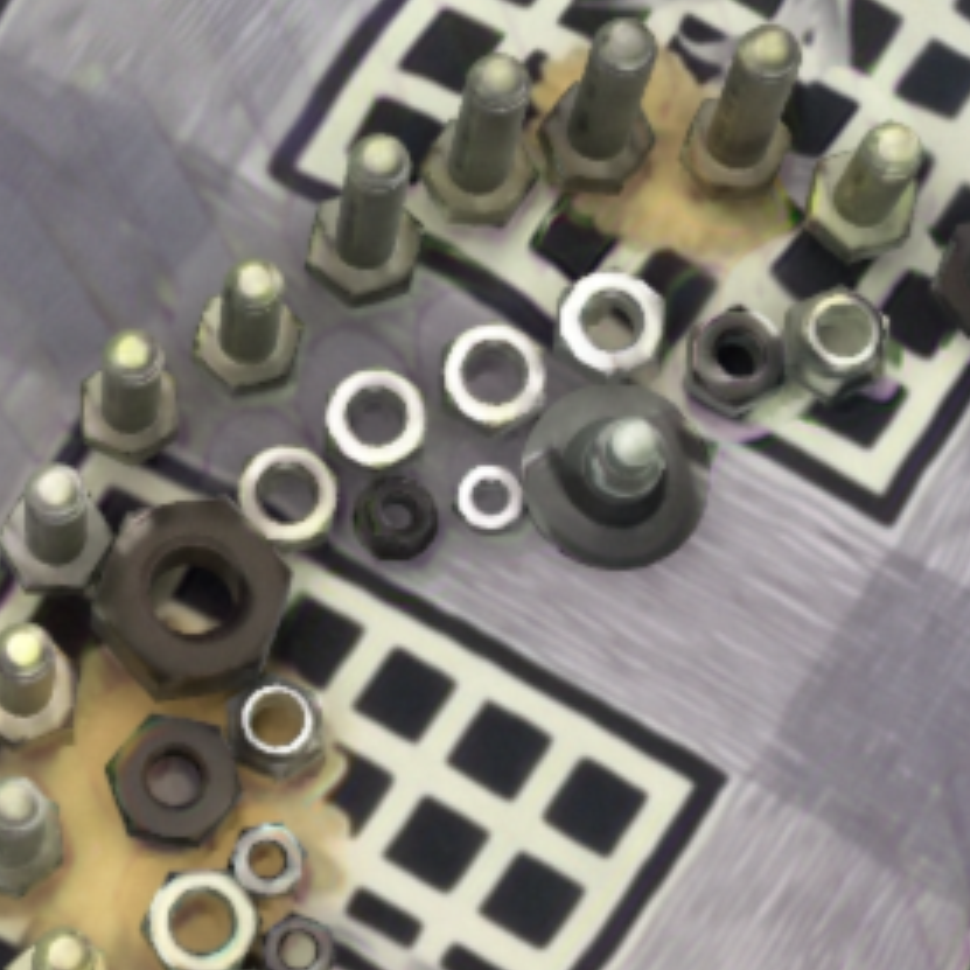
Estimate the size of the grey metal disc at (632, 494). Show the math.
Physical size ≈ 3.4 cm
Edges: (548, 409), (682, 544)
Size in the image = √((682 - 548)² + (544 - 409)²) = 190 px
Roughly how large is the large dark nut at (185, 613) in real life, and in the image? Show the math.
Physical size ≈ 3.9 cm
Edges: (156, 703), (225, 493)
Size in the image = √((225 - 156)² + (703 - 493)²) = 221 px
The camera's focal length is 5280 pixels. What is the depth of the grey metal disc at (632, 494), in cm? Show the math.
Depth = focal length · physical size / size in the image = 5280 · 3.4 / 190 = 94.5 cm
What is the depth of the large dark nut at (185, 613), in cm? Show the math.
Depth = focal length · physical size / size in the image = 5280 · 3.9 / 221 = 93.2 cm
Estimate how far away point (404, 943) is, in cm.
94.1
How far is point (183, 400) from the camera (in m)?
0.962
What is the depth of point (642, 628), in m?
0.955
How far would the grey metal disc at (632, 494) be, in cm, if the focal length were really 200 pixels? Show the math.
Depth = focal length · physical size / size in the image = 200 · 3.4 / 190 = 3.6 cm
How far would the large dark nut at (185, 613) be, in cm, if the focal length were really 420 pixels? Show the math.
Depth = focal length · physical size / size in the image = 420 · 3.9 / 221 = 7.4 cm
